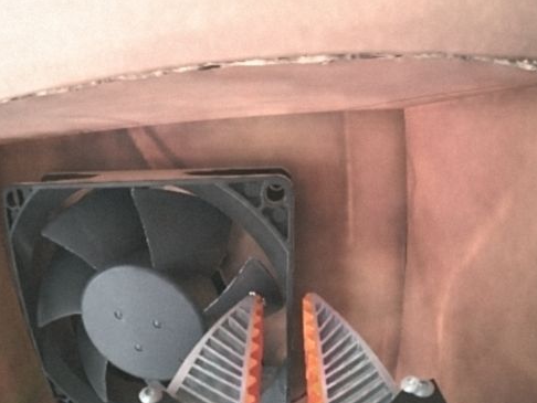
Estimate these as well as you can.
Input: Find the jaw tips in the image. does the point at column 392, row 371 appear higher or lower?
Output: In the image, the point at column 392, row 371 appears lower than the jaw tips.
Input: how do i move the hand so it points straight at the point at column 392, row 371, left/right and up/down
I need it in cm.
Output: For a straight-on approach to the point at column 392, row 371, shift the end effector 4.4 cm to the right and 4.2 cm down.
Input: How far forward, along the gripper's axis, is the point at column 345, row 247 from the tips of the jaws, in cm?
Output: Along the tool axis, the point at column 345, row 247 sits beyond the tool tip by 2.2 cm.
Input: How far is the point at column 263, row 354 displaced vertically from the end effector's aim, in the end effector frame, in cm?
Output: In the gripper frame, the point at column 263, row 354's up/down displacement from the approach line is 3.2 cm down.
